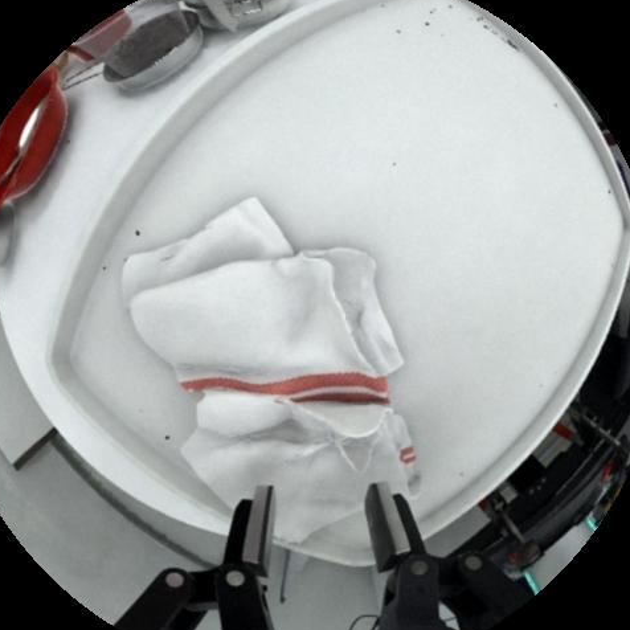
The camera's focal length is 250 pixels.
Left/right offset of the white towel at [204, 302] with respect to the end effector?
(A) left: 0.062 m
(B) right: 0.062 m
A
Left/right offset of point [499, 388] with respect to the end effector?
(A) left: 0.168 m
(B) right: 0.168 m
B
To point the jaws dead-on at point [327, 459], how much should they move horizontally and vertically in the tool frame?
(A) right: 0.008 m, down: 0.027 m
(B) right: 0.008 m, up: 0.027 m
A
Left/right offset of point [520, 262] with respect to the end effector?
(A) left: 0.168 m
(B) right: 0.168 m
B
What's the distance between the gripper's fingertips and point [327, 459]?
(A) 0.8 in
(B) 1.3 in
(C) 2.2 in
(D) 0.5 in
C
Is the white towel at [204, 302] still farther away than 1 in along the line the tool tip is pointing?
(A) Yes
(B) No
A
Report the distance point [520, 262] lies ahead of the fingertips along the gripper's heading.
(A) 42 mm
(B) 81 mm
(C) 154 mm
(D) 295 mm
B
